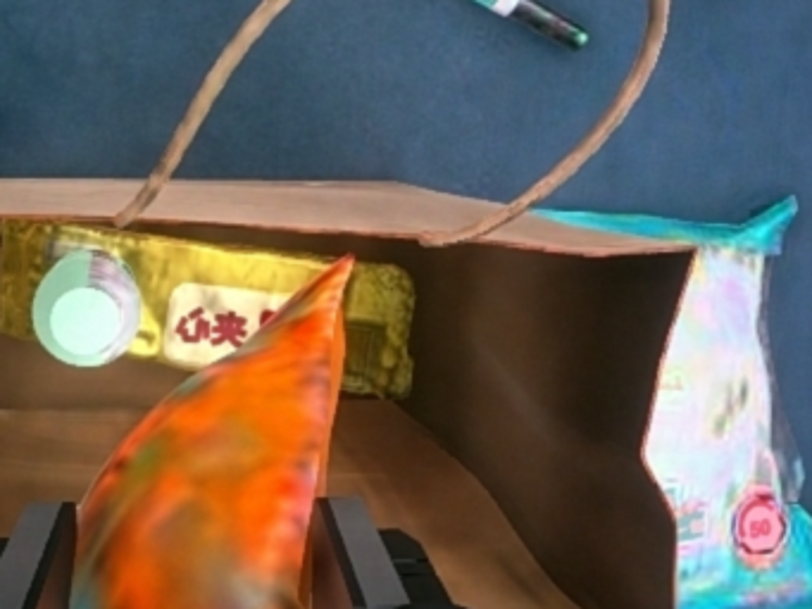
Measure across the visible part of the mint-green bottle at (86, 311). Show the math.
Real size ≈ 4.2 cm
Edge pixels: (86, 250), (86, 365)
Size in the image = 365 − 250 = 115 px
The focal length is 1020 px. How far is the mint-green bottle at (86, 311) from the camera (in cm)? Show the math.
Depth = focal length × real size ÷ size in the image = 1020 × 4.2 ÷ 115 = 37.3 cm
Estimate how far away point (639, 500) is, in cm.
25.9
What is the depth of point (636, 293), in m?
0.260
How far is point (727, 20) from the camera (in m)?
0.526
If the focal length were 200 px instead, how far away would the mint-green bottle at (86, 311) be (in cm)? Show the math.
Depth = focal length × real size ÷ size in the image = 200 × 4.2 ÷ 115 = 7.3 cm
